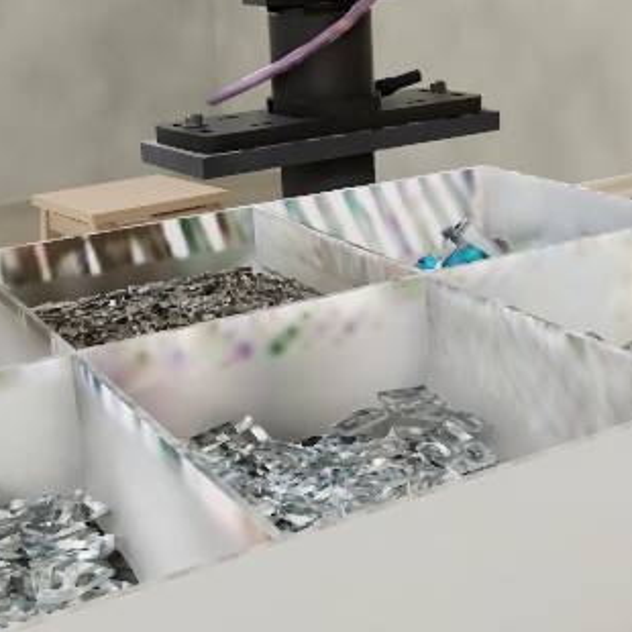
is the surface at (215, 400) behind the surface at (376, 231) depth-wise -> No.
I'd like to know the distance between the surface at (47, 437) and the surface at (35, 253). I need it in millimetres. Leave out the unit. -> 93
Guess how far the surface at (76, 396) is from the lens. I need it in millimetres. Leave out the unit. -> 226
